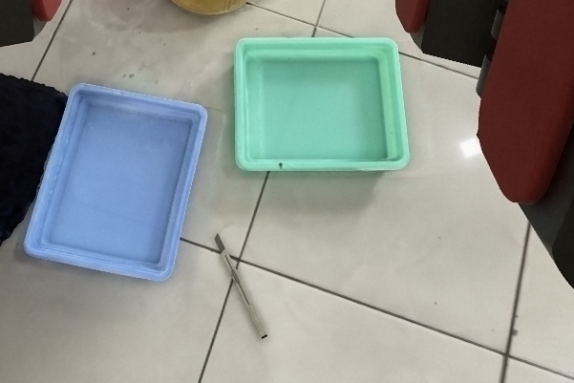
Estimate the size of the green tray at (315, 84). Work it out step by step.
Actual span ≈ 26.8 cm
Opposite edges: (234, 104), (403, 104)
Span in the image = 403 - 234 = 169 px
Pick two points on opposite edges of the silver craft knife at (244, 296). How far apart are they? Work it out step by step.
Actual span ≈ 15.9 cm
Opposite edges: (215, 235), (264, 337)
Span in the image = sqrt((264 - 215)^2 + (337 - 235)^2) = 113 px
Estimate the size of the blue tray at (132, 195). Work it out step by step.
Actual span ≈ 26.7 cm
Opposite edges: (95, 269), (135, 93)
Span in the image = sqrt((135 - 95)^2 + (269 - 93)^2) = 180 px
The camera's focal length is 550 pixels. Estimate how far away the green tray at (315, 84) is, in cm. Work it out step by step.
Depth = focal length * actual span / span in the image = 550 * 26.8 / 169 = 87.2 cm
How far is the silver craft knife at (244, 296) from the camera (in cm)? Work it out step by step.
Depth = focal length * actual span / span in the image = 550 * 15.9 / 113 = 77.4 cm
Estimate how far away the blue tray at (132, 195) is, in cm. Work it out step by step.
Depth = focal length * actual span / span in the image = 550 * 26.7 / 180 = 81.6 cm
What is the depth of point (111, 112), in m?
0.876
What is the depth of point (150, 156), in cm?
85.7
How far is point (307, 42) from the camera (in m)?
0.888
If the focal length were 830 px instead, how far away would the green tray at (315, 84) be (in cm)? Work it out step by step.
Depth = focal length * actual span / span in the image = 830 * 26.8 / 169 = 131.6 cm
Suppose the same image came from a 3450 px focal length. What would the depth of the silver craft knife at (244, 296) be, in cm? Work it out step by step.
Depth = focal length * actual span / span in the image = 3450 * 15.9 / 113 = 485.4 cm
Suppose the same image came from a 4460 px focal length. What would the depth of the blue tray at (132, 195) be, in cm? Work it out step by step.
Depth = focal length * actual span / span in the image = 4460 * 26.7 / 180 = 661.6 cm
